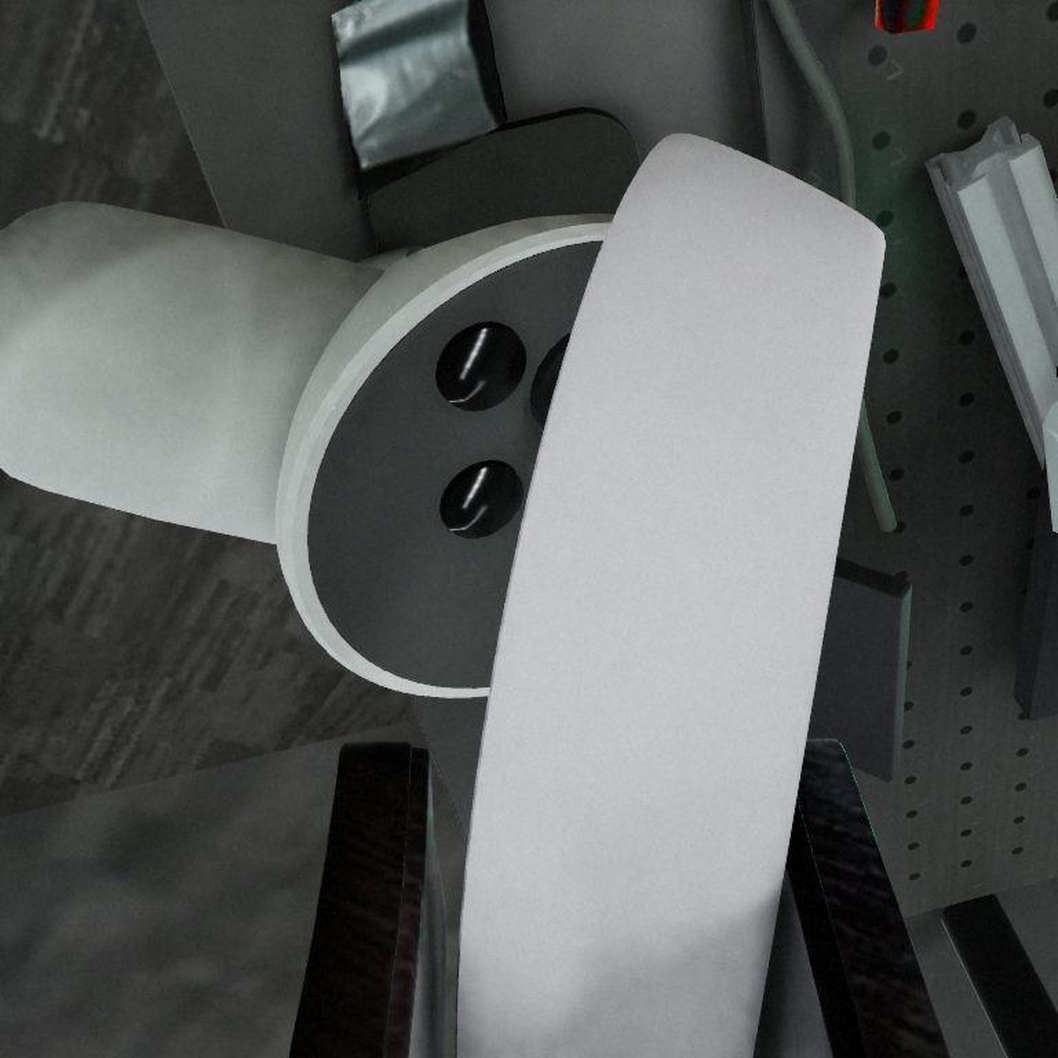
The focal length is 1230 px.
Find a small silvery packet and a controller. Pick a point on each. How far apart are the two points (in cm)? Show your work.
Small silvery packet: at (436, 101), depth ≈ 33.8 cm
Controller: at (486, 486), depth ≈ 13.8 cm
Offset across the image ≈ 11.5 cm
Depth offset = 33.8 - 13.8 = 20.0 cm
Distance = √(offset across the image² + depth offset²) = √(11.5² + 20.0²) = 23.1 cm
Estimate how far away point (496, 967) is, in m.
0.08
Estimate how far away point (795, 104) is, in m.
0.34
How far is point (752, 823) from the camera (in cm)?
7.8
